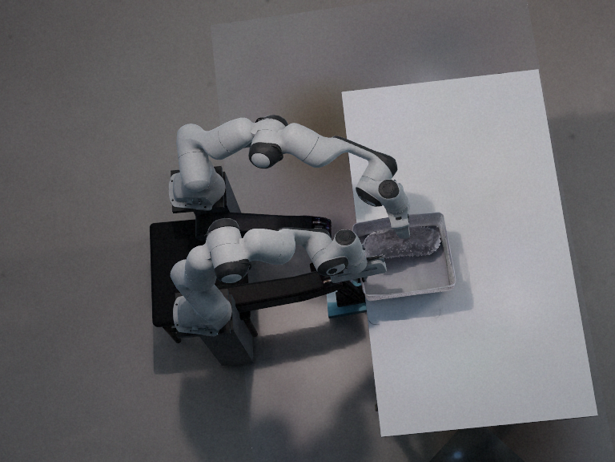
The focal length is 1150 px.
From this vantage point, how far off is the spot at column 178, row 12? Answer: About 5.53 m
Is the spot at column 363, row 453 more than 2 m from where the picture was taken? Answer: Yes
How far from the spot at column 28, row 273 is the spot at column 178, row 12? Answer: About 1.45 m
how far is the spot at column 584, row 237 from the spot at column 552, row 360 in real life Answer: About 1.06 m
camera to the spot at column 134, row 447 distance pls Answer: About 4.92 m
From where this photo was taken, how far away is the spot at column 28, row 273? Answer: About 5.19 m
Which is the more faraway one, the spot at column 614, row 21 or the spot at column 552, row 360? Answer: The spot at column 614, row 21
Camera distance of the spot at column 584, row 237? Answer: About 5.06 m
